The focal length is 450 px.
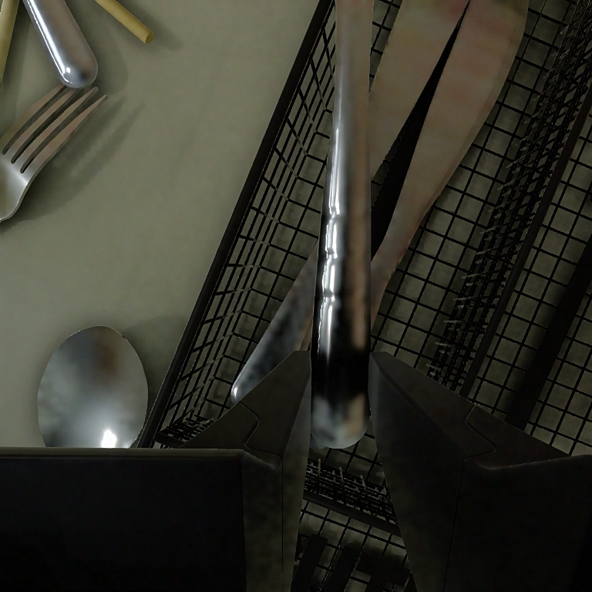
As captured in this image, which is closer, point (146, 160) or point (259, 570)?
point (259, 570)

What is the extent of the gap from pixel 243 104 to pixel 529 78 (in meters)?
0.117

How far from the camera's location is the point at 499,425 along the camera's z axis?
0.069 m

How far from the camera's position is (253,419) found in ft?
0.231

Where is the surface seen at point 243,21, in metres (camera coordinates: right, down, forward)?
(-0.021, -0.109, 0.180)

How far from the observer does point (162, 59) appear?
179 mm

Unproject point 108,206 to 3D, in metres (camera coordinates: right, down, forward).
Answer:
(-0.075, -0.036, 0.181)

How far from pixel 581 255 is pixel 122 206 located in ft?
0.613

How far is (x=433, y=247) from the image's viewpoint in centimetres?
18.6

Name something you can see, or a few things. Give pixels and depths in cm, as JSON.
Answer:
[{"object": "silver knife", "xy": [450, 112], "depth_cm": 17.6}, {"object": "silver fork", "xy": [11, 186], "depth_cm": 16.8}]

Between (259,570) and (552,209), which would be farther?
(552,209)

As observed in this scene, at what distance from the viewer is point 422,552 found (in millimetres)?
75

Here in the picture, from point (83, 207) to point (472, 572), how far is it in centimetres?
17.7

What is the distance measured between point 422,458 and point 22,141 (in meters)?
0.176

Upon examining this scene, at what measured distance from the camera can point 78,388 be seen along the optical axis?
7.01 inches

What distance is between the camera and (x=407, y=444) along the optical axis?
8.1 cm

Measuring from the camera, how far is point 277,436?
0.213ft
